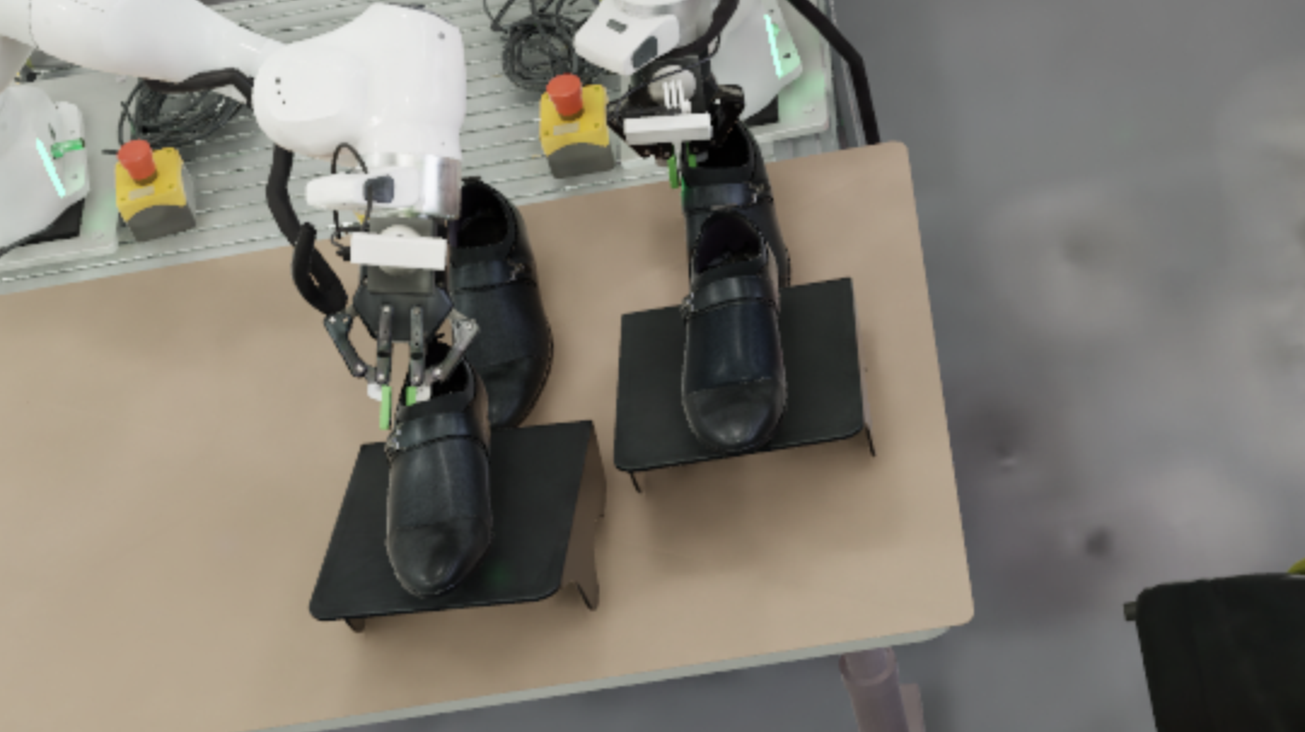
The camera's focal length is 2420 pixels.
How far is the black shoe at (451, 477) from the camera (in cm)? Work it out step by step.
Actual size ≈ 8.4 cm
Opposite edges: (389, 479), (487, 477)
Size in pixels = √((487 − 389)² + (479 − 477)²) = 98 px
Distance from the camera = focal length × actual size ÷ size in pixels = 2420 × 8.4 ÷ 98 = 207.4 cm
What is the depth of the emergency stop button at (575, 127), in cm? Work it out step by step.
Actual size ≈ 11.1 cm
Opposite edges: (567, 75), (583, 173)
Size in pixels = √((583 − 567)² + (173 − 75)²) = 99 px
Distance from the camera = focal length × actual size ÷ size in pixels = 2420 × 11.1 ÷ 99 = 271.3 cm
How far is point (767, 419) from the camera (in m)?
1.99
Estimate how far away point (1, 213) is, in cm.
269.0
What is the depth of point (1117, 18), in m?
3.81
